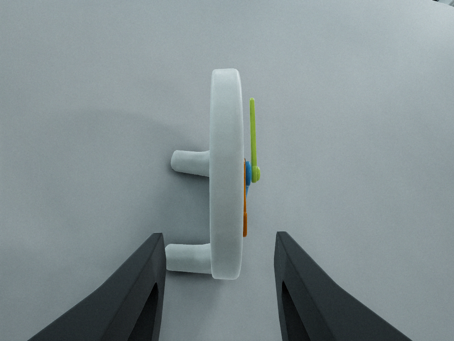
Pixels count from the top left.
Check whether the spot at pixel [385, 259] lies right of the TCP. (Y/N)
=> Y
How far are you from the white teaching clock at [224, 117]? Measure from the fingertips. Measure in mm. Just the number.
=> 43
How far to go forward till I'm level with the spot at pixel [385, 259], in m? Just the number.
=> 0.075
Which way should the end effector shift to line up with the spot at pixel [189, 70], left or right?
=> left
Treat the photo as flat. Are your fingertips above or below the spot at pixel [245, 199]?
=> below
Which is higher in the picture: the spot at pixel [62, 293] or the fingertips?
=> the fingertips
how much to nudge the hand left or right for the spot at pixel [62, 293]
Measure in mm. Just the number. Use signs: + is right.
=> -69
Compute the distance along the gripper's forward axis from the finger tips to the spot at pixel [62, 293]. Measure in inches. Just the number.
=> 0.8
